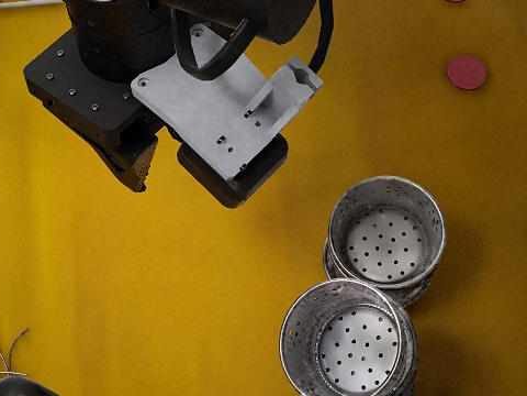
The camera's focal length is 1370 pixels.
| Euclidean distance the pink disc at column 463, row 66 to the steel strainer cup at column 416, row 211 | 178 millimeters |
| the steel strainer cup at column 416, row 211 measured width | 75 millimeters |
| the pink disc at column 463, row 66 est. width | 29 millimeters |
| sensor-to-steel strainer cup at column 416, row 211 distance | 912 millimeters |
